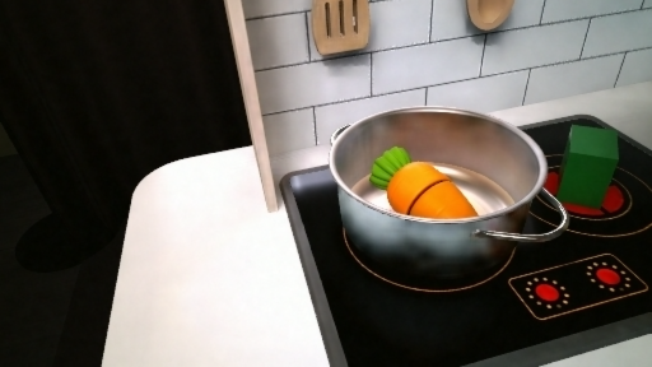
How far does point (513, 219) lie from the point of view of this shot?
22.4 cm

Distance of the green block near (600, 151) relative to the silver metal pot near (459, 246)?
12.3 cm

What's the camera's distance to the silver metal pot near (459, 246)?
22.1 cm

